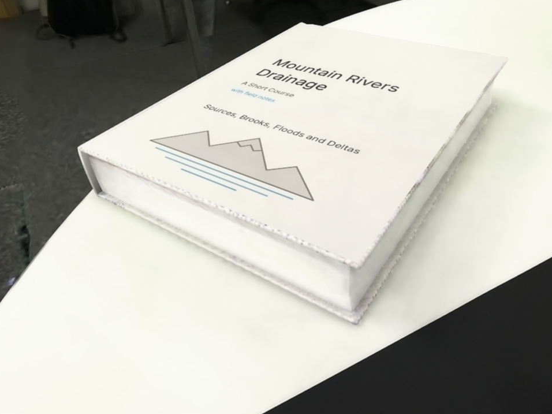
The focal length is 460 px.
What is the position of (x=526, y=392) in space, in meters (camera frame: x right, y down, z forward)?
(0.098, 0.072, 0.176)

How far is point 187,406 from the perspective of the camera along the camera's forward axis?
188 mm

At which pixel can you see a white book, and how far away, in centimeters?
(298, 148), 24.9 centimeters

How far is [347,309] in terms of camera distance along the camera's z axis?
0.689ft

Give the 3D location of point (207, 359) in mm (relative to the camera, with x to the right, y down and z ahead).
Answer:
(-29, 65, 203)

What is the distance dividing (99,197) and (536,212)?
263mm

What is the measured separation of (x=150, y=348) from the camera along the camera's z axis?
0.689 ft

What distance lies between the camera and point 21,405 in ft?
0.643

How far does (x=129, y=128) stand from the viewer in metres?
0.284

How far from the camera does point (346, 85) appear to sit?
0.994ft

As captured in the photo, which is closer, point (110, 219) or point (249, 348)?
point (249, 348)

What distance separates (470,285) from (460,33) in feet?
1.125

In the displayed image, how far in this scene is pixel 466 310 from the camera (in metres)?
0.205

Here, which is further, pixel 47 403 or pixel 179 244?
pixel 179 244

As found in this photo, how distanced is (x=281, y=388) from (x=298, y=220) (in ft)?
0.230

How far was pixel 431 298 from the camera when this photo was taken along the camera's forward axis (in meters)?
0.215

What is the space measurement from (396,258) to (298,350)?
70mm

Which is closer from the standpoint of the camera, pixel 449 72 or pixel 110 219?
pixel 110 219
